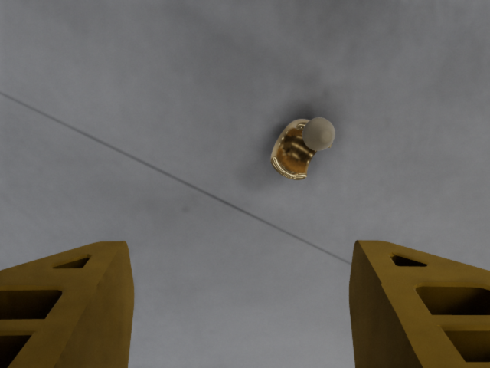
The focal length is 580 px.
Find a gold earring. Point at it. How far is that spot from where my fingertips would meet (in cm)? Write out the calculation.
Where the fingertips would meet: pixel (241, 259), depth ≈ 10.2 cm
Gold earring: pixel (293, 142), depth ≈ 12.6 cm
Forward = object depth - fingertip depth = 12.6 - 10.2 = 2.4 cm
Right of the fingertips ≈ 1.1 cm
Down from the fingertips ≈ -2.2 cm
Total distance = sqrt(forward^2 + right^2 + down^2) = sqrt(2.4^2 + 1.1^2 + (-2.2)^2) = 3.4 cm
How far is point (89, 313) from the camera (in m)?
0.074
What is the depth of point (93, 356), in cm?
7.5
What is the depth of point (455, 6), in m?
0.109
